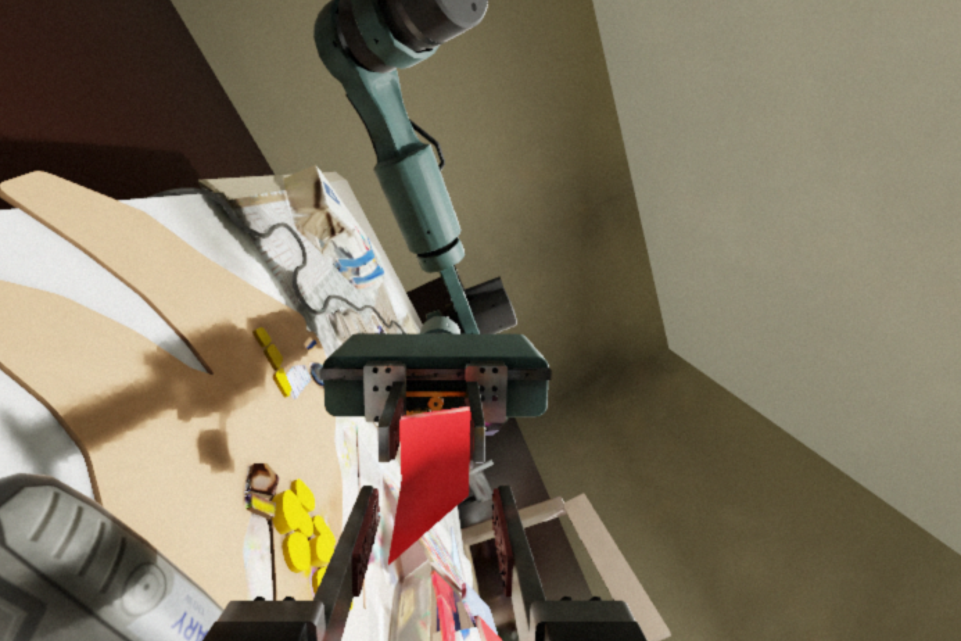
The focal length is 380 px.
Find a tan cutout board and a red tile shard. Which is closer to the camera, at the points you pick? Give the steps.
Tan cutout board: at (133, 419), depth ≈ 21.1 cm
Red tile shard: at (433, 487), depth ≈ 18.0 cm
Depths: 18.0 < 21.1
Answer: red tile shard
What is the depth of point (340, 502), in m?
0.375
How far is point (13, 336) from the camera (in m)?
0.174
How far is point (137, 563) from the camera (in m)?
0.144
